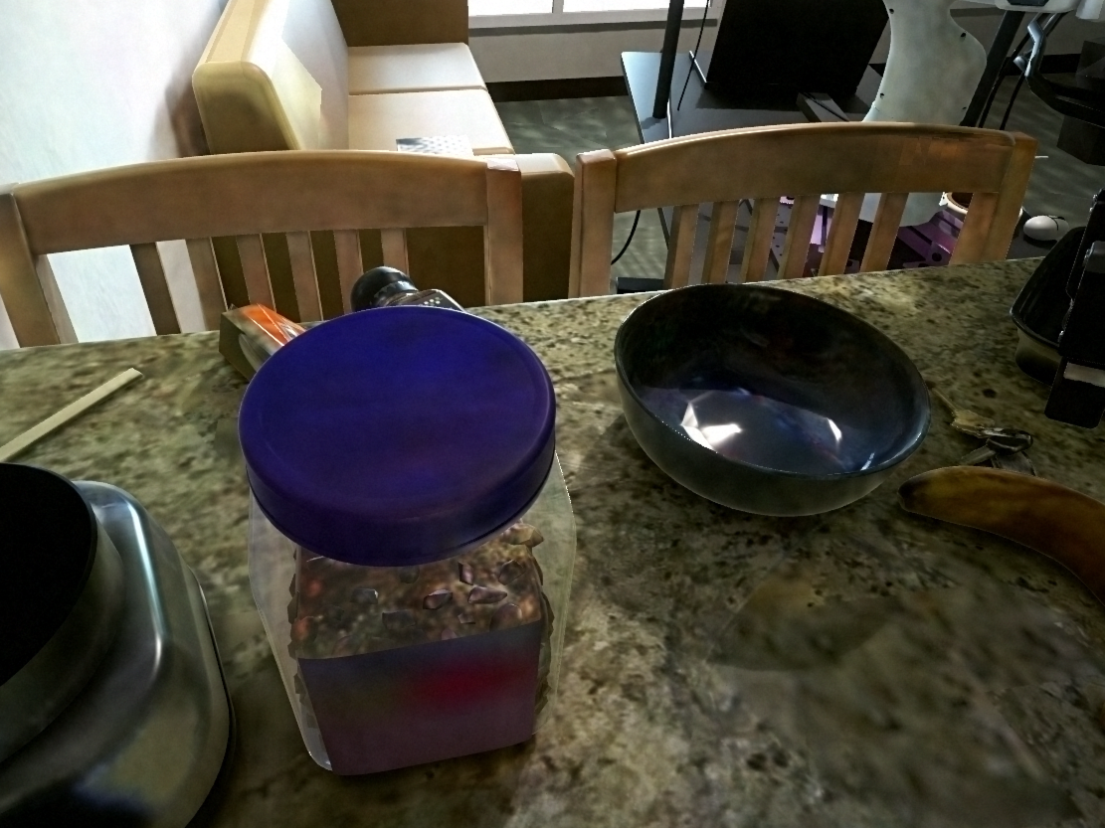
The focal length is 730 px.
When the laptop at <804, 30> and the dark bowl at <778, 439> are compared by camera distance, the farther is the laptop.
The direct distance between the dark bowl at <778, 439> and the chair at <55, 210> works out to 0.610 m.
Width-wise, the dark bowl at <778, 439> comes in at 0.178 m.
